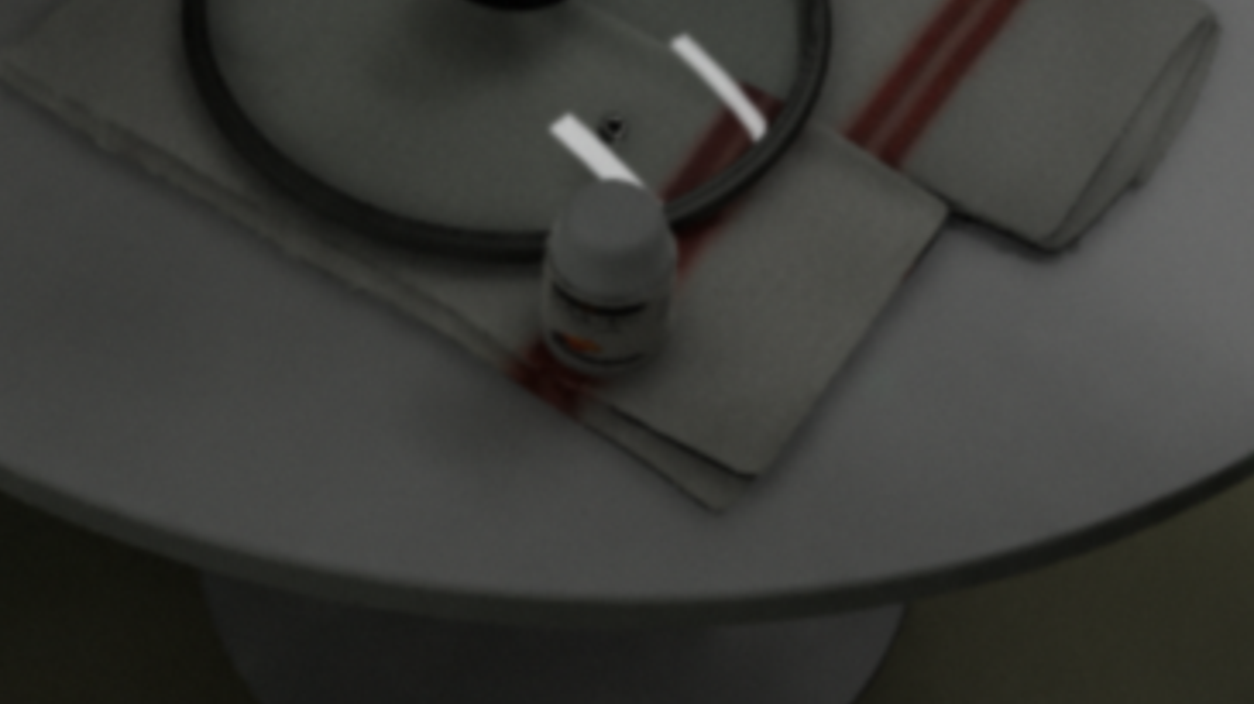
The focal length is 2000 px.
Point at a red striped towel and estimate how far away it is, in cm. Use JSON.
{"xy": [833, 262], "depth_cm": 73.1}
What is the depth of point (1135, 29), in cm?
81.6
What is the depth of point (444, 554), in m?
0.651
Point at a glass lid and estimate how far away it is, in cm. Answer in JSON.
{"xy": [510, 46], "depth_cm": 73.7}
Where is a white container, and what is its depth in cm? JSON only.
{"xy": [602, 341], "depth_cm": 67.1}
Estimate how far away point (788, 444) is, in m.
0.692
